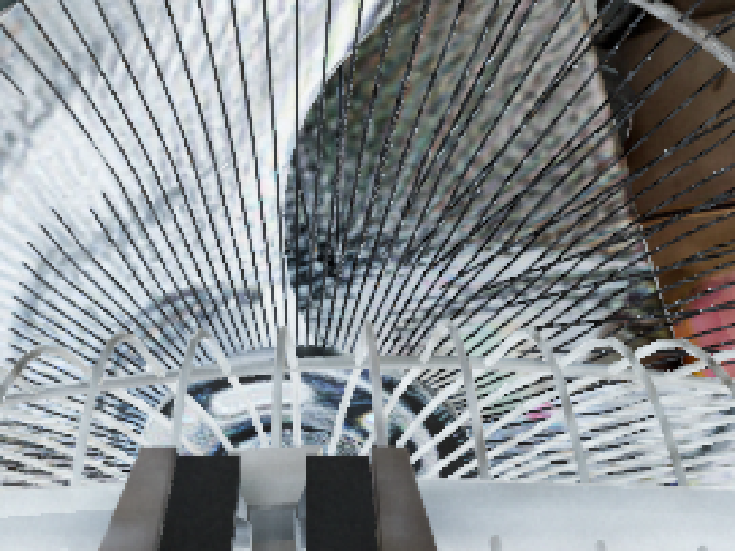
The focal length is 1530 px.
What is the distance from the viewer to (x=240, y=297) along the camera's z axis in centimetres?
47.6

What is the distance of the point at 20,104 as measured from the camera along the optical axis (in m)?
0.422

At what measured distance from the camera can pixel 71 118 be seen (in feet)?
1.405

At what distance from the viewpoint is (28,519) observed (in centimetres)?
19.3

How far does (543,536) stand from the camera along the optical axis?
7.64 inches

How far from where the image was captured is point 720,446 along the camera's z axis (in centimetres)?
50.5

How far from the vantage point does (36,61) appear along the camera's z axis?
1.372ft

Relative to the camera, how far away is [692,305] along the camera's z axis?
1206mm
